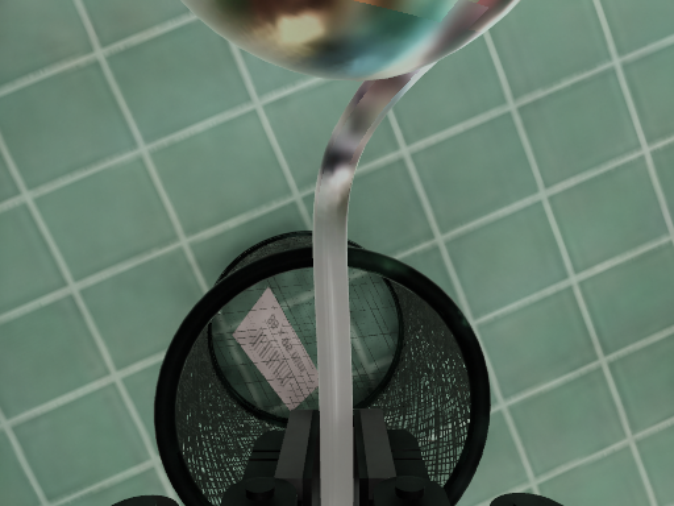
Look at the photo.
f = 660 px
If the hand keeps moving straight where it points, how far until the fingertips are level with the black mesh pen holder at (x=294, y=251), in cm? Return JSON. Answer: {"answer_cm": 2.8}
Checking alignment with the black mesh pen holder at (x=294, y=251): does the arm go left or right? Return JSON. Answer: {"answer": "left"}
